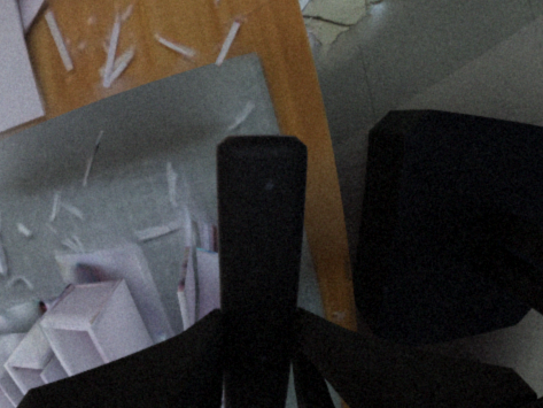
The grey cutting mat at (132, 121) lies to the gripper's left.
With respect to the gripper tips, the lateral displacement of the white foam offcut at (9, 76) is 15 cm left.
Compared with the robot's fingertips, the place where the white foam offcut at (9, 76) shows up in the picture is higher.
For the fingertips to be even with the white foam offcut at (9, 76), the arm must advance 10 cm.
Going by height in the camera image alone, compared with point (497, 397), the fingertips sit higher.
